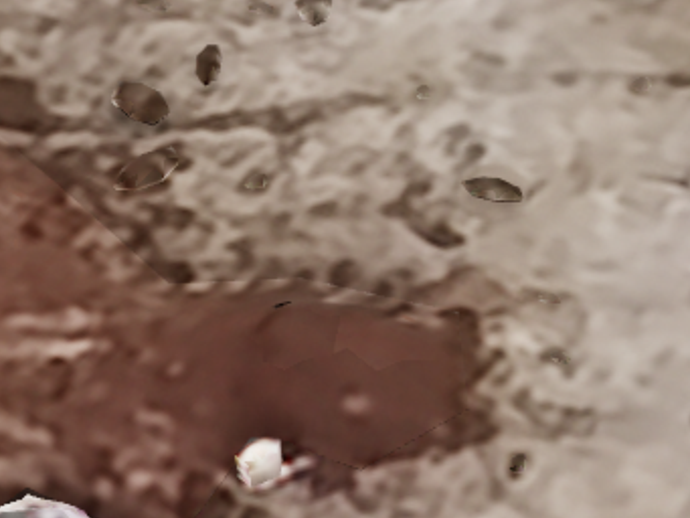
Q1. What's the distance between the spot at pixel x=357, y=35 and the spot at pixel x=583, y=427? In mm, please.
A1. ~106 mm

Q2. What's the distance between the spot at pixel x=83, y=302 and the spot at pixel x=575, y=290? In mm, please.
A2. ~95 mm

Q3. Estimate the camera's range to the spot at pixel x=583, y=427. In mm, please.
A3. ~964 mm

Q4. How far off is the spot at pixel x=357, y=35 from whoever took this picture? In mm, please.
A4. ~1023 mm

